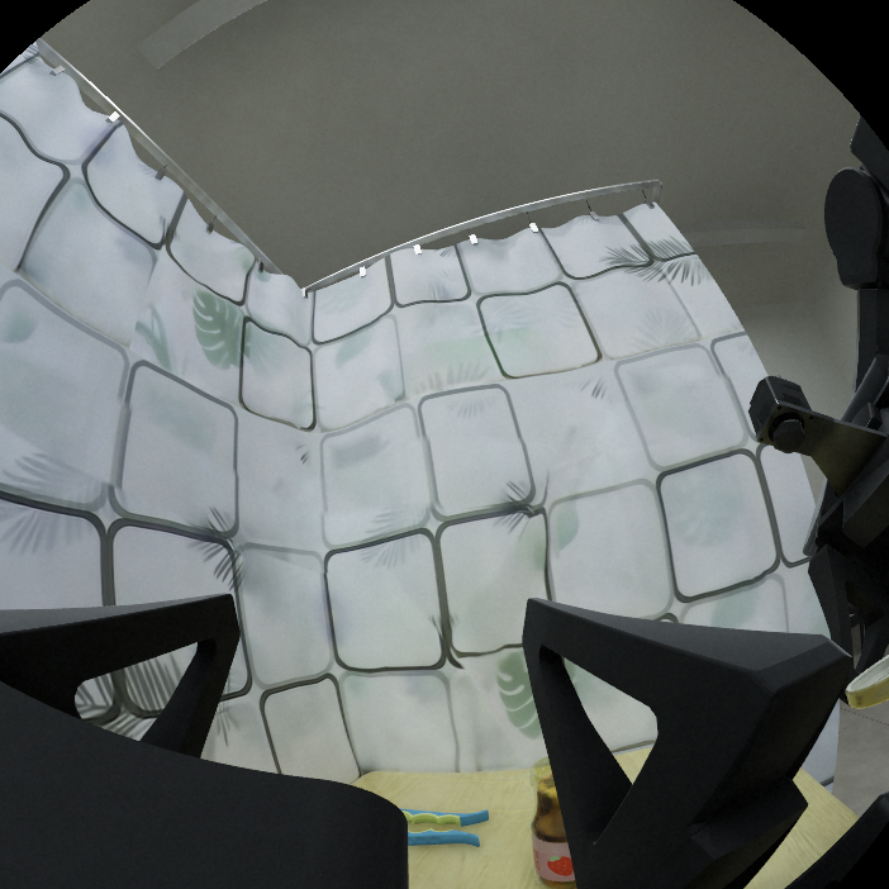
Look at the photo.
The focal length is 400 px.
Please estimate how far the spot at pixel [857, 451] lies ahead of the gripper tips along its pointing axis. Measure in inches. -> Along where the gripper points, the separation between its tips and the spot at pixel [857, 451] is 0.6 inches.
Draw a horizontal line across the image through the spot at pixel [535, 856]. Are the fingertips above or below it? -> The fingertips appear above the spot at pixel [535, 856] in the image.
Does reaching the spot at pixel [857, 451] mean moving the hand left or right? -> The spot at pixel [857, 451] is positioned to the gripper's right.
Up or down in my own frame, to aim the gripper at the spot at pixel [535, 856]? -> In the end effector's frame, the vertical direction toward the spot at pixel [535, 856] is down.
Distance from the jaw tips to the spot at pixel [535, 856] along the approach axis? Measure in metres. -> Along the gripper's pointing direction, the spot at pixel [535, 856] lies ahead of the fingertips by 0.056 metres.
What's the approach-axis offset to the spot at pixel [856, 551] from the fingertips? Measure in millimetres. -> Ignoring sideways offset, the spot at pixel [856, 551] is ahead of the fingertips along the approach axis by 19 millimetres.
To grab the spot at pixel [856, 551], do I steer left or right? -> Compared with the jaws, the spot at pixel [856, 551] is off to the right.
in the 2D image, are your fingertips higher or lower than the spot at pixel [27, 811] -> The fingertips are higher in the 2D image.
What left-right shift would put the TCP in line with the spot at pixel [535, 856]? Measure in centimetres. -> The side-to-side move that centers the gripper on the spot at pixel [535, 856] is 11.1 centimetres to the right.
